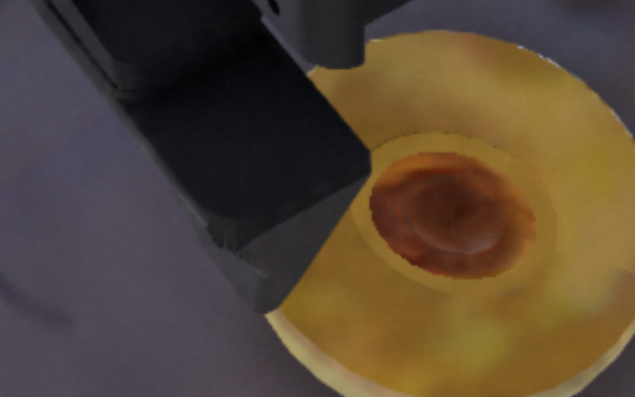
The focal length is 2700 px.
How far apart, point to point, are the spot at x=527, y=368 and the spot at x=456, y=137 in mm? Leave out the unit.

39

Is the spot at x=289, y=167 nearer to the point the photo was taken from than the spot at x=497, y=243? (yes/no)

Yes.

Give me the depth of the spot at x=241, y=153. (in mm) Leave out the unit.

308

